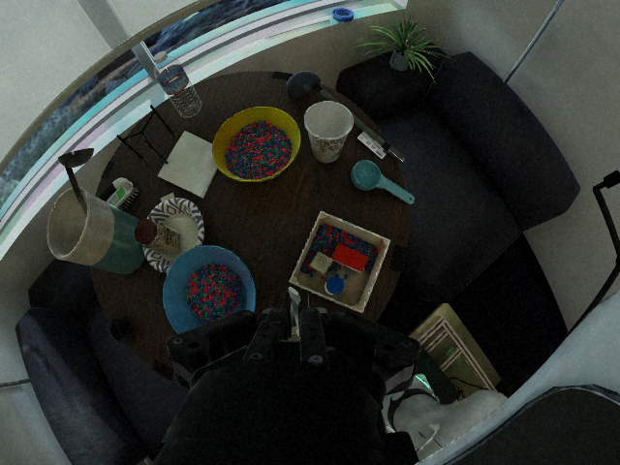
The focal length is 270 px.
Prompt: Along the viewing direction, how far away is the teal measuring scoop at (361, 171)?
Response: Approximately 20.9 inches.

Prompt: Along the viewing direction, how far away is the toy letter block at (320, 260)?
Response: Approximately 18.1 inches.

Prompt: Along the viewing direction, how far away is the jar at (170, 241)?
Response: Approximately 18.3 inches.

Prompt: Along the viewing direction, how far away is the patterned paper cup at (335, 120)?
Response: Approximately 19.4 inches.

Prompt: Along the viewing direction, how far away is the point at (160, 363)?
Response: Approximately 17.7 inches.

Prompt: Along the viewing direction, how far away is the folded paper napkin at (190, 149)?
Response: Approximately 21.7 inches.

